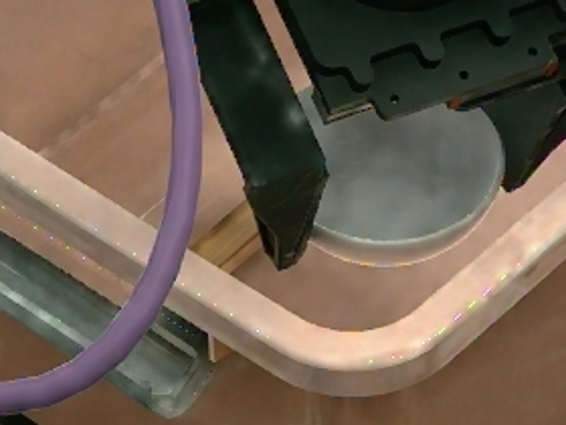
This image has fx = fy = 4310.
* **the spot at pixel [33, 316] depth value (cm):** 111.8
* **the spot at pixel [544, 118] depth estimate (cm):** 115.7
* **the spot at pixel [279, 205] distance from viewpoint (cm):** 112.7
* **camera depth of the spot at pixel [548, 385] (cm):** 118.8
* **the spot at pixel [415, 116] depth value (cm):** 120.8
